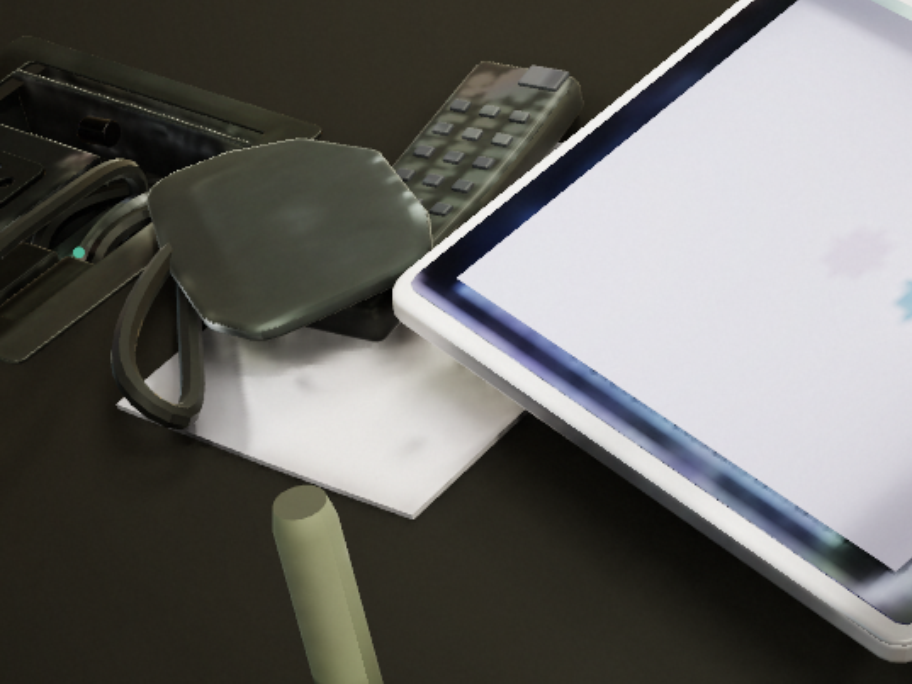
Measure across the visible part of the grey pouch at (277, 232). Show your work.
Physical span ≈ 8.5 cm
Edge pixels: (174, 278), (399, 178)
Span in pixels = sqrt((399 - 174)^2 + (278 - 178)^2) = 246 px
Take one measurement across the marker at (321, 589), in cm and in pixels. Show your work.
Physical span ≈ 1.8 cm
Edge pixels: (290, 598), (354, 580)
Span in pixels = sqrt((354 - 290)^2 + (598 - 580)^2) = 66 px
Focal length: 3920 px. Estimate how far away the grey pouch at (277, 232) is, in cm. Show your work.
Depth = focal length * physical span / span in pixels = 3920 * 8.5 / 246 = 135.4 cm
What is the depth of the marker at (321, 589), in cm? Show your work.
Depth = focal length * physical span / span in pixels = 3920 * 1.8 / 66 = 106.9 cm
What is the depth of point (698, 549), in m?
1.214
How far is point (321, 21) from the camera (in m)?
1.520
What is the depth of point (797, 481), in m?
1.154
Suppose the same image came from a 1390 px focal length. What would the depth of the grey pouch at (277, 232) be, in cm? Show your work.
Depth = focal length * physical span / span in pixels = 1390 * 8.5 / 246 = 48.0 cm
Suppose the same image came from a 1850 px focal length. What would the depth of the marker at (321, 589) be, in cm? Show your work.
Depth = focal length * physical span / span in pixels = 1850 * 1.8 / 66 = 50.5 cm
